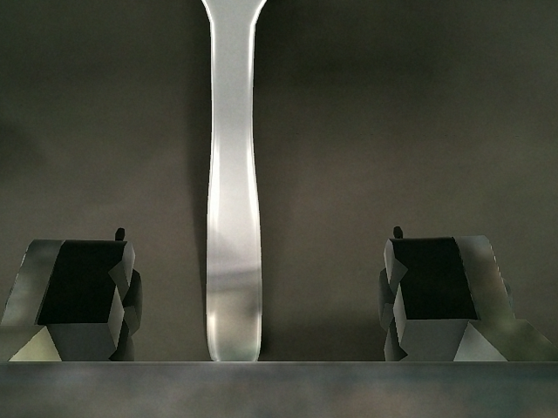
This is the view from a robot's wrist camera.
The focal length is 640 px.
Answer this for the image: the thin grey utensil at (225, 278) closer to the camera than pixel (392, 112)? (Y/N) N
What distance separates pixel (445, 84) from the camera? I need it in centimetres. 13.5 cm
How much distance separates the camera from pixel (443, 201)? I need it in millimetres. 160 mm
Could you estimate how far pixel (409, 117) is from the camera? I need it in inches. 5.5 in
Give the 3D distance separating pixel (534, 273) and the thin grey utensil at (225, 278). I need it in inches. 3.4 in
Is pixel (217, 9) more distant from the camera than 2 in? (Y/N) Y
